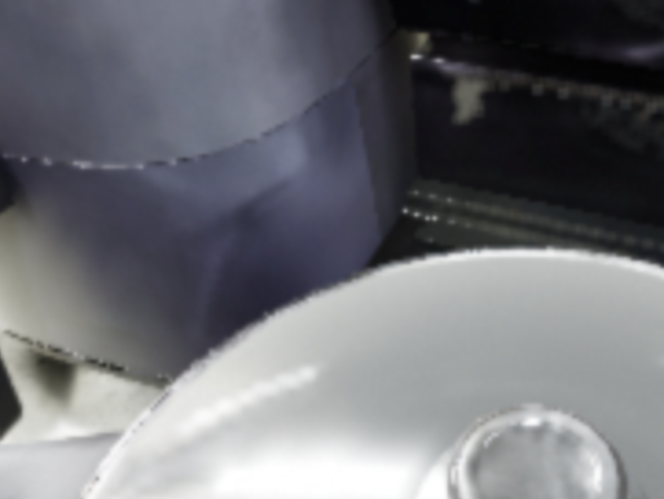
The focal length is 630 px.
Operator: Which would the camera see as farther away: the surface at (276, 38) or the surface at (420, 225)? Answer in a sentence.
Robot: Of the surface at (276, 38) and the surface at (420, 225), the one farther from the camera is the surface at (420, 225).
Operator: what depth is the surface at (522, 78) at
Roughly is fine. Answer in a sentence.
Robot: The surface at (522, 78) lies at roughly 33 cm from the camera.
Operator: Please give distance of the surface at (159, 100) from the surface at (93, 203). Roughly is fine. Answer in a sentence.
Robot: The surface at (93, 203) lies at a distance from the surface at (159, 100) of about 6 cm.
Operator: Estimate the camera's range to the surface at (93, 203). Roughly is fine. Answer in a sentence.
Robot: The camera is separated from the surface at (93, 203) by 31 cm.
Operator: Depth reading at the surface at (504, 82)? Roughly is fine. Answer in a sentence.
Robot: The z-distance from the camera to the surface at (504, 82) is 34 cm.
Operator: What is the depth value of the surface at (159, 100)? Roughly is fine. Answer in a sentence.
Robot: The surface at (159, 100) appears at a camera distance of 27 cm.
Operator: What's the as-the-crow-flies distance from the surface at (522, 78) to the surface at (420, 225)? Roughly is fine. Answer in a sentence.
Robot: The Euclidean distance from the surface at (522, 78) to the surface at (420, 225) measures 10 cm.
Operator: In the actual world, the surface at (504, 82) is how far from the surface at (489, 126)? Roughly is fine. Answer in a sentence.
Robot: From the surface at (504, 82) to the surface at (489, 126) it is 3 cm.
